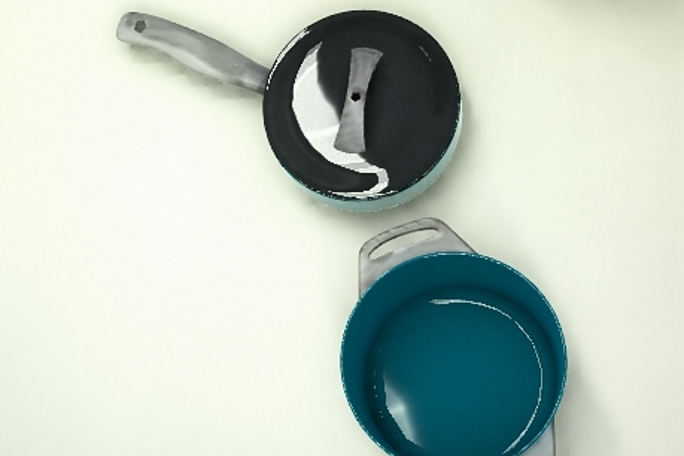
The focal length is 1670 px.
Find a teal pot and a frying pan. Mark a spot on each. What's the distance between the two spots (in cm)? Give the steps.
Teal pot: pixel (477, 319), depth ~ 92.1 cm
Frying pan: pixel (201, 49), depth ~ 97.0 cm
Difference in the image plane ~ 21.6 cm
Depth difference = 97.0 - 92.1 = 4.9 cm
Distance = sqrt(difference in the image plane**2 + depth difference**2) = sqrt(21.6**2 + 4.9**2) = 22.1 cm
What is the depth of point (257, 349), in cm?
93.5
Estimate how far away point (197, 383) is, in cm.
93.3
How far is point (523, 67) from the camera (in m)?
0.965
